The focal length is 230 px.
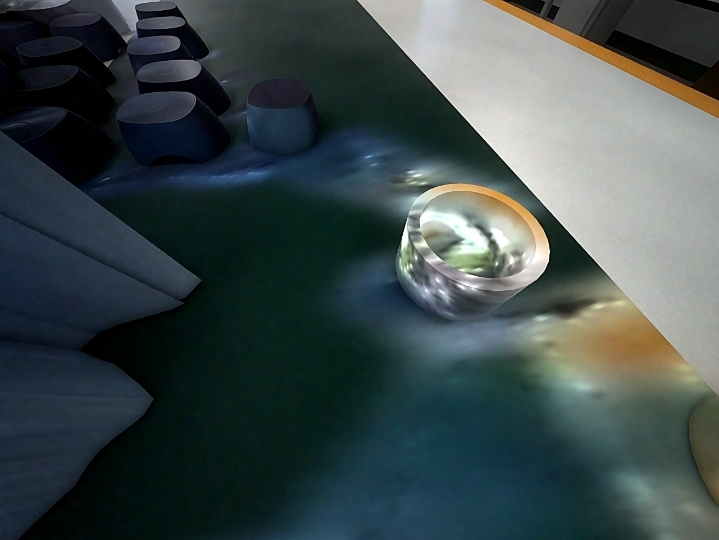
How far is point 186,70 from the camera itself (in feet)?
0.950

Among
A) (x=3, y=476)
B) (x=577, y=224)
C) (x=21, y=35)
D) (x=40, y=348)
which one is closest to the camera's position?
(x=3, y=476)

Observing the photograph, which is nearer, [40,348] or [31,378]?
[31,378]

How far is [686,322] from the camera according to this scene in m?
0.176

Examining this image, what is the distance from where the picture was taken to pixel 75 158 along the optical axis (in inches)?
8.97

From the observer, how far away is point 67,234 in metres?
0.108

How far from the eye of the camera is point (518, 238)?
163 mm

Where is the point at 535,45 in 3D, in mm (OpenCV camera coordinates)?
(382, -487, 500)

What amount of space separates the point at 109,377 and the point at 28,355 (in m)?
0.034

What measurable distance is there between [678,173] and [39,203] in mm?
549

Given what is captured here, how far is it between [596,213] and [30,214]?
15.94 inches

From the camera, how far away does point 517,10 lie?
2.120 feet

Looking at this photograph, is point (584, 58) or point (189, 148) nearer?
point (189, 148)

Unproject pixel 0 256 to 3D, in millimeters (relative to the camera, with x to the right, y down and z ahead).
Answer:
(-157, -6, 100)

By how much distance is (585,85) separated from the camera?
0.397m

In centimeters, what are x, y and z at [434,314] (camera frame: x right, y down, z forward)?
(5.6, 3.3, 17.2)

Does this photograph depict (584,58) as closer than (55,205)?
No

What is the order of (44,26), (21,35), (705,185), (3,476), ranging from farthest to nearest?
1. (44,26)
2. (21,35)
3. (705,185)
4. (3,476)

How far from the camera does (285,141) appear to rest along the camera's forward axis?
0.262 meters

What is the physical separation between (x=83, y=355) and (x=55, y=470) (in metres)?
0.063

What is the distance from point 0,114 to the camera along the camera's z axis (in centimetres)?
22.6

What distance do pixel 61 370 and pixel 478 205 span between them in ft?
0.889

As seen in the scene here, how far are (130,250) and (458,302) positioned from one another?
7.72 inches
